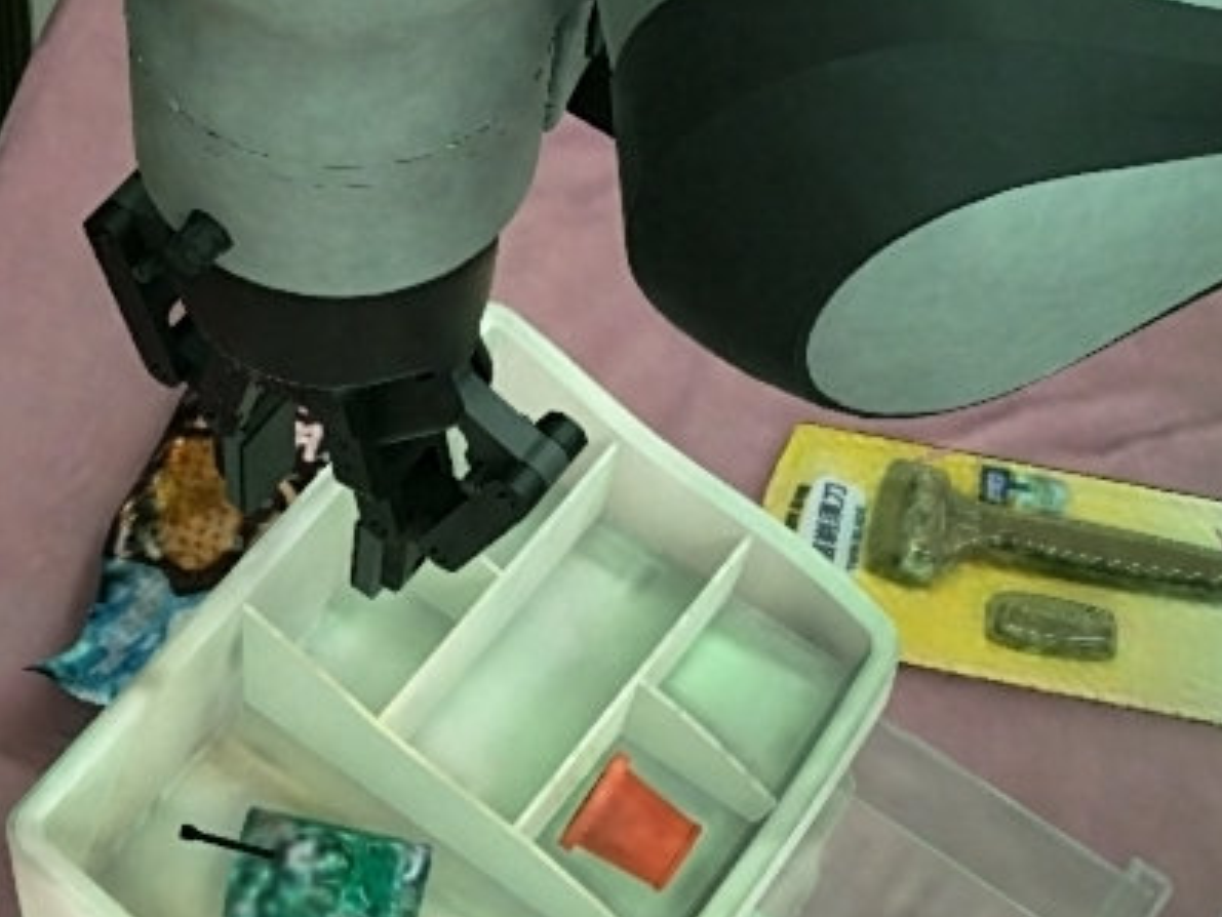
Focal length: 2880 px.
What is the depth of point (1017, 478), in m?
1.069
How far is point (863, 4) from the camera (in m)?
0.455
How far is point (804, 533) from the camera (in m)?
1.053
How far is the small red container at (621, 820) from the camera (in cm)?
75.1
